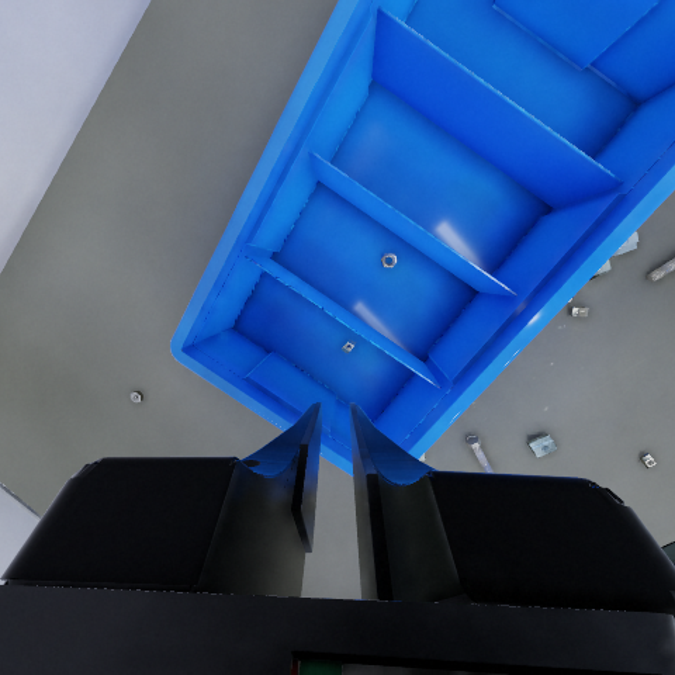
To get my fingers lined up with the spot at (547, 446), which way and how far do I move sideways?
A: 211 millimetres to the right
B: 211 millimetres to the left
=> A
how far is the spot at (526, 242) away from the gripper tips
A: 353 millimetres
B: 206 millimetres
=> B
Advance the TCP 21 millimetres along its approach direction: would it remain short of the spot at (547, 446)?
A: Yes
B: No
=> A
I want to know the distance between the gripper fingertips and the spot at (260, 110).
A: 77 millimetres
B: 140 millimetres
C: 254 millimetres
D: 42 millimetres
=> C
